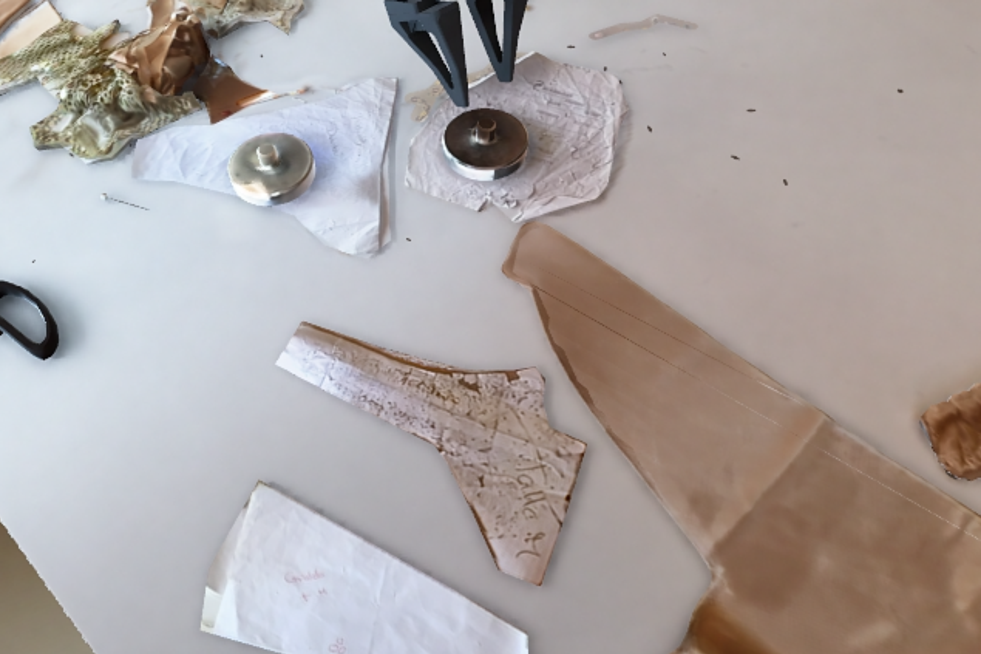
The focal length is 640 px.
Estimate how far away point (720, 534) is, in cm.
37.8
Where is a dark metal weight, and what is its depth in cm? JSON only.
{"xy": [475, 152], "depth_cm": 50.9}
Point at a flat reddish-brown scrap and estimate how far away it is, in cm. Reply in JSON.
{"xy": [229, 98], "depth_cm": 57.3}
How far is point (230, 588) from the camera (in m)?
0.376
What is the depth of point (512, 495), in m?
0.394
